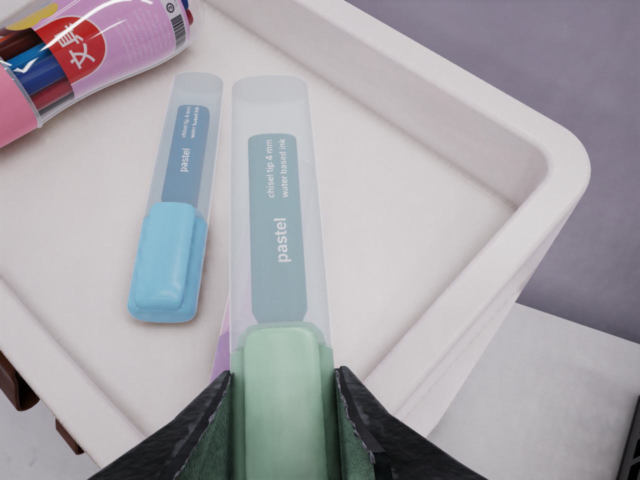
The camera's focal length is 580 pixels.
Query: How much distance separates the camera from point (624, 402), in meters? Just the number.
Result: 0.453
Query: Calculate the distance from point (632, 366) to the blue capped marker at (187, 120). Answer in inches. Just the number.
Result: 16.2
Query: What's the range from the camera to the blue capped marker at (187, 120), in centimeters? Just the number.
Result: 24.8
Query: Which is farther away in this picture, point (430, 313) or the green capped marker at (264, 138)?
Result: point (430, 313)
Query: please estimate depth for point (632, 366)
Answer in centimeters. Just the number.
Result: 47.0
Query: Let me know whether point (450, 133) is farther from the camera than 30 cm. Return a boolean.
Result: False
